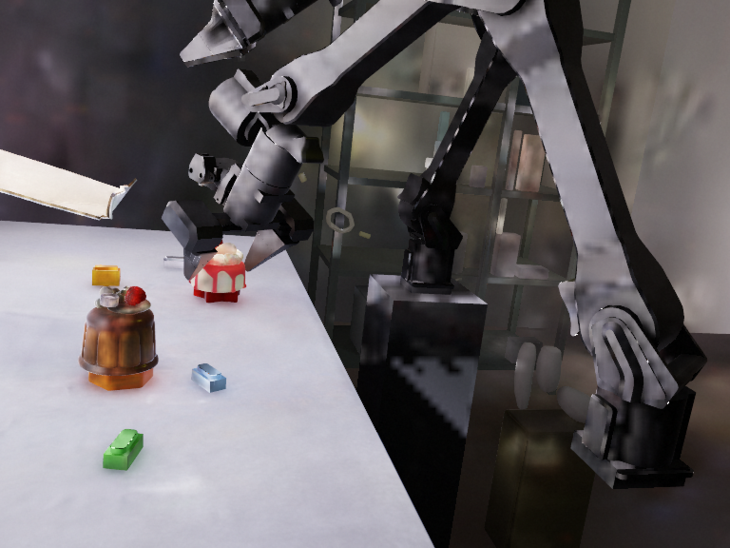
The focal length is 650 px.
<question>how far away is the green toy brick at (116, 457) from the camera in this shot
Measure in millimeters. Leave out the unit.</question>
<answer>424</answer>
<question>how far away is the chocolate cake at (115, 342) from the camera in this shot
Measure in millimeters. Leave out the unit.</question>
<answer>521</answer>
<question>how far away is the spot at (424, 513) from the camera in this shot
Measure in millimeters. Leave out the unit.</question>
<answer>1000</answer>
